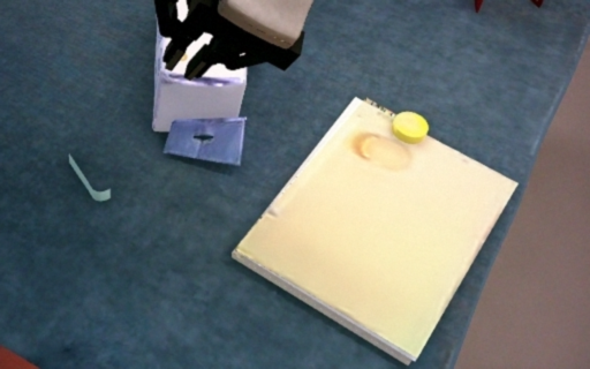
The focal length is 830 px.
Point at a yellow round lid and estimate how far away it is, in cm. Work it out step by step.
Location: (417, 126)
Edges: (394, 120), (426, 136)
Apparent size = √((426 - 394)² + (136 - 120)²) = 36 px
Actual size ≈ 4.3 cm
Distance from the camera = focal length · actual size / apparent size = 830 · 4.3 / 36 = 99.1 cm
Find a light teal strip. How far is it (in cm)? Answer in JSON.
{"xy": [99, 195], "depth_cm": 89.2}
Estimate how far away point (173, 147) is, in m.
0.949
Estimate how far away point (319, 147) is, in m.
0.990
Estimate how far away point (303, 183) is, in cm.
93.7
